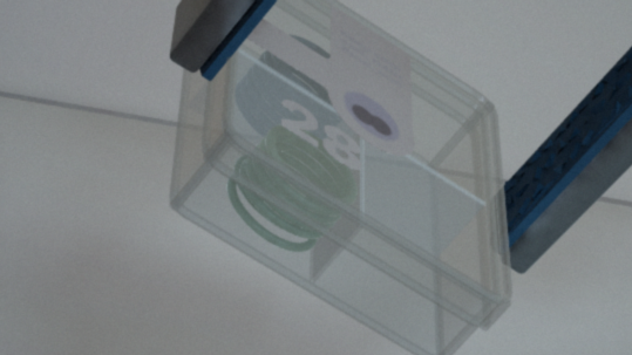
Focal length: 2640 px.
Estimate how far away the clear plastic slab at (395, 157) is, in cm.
52.8
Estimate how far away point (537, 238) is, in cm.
51.3
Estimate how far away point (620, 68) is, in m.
0.51
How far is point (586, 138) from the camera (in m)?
0.50
